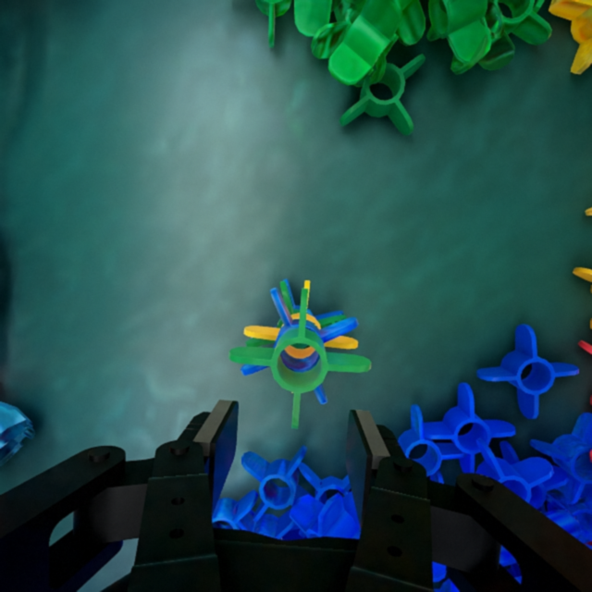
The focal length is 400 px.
What is the distance between the camera and point (x=72, y=568)? Reply in plain English. It's about 89 millimeters away.
how much behind the yellow connector near (x=265, y=330) is the blue connector near (x=487, y=426)
Reply in plain English. Just about 34 millimeters.
Please give distance of point (x=314, y=367) from the blue connector near (x=487, y=426). Reply in plain English. About 129 millimeters apart.
Report the depth value at point (x=281, y=453). Reply in plain English. Looks like 258 millimeters.
Work out how much farther point (x=409, y=8) lies from the camera than point (x=314, y=367) does. Reply in plain English. Approximately 36 millimeters.
Of the two, point (x=514, y=455) and the green connector near (x=298, y=381), which is closest to the camera? Reply in plain English. The green connector near (x=298, y=381) sits closer.
In this photo, does point (x=517, y=98) lie less than 500 millimeters from the point the shot was taken from? Reply YES or NO. YES
How far does the camera sit from point (x=258, y=100)? Reply in plain English. 236 millimeters.
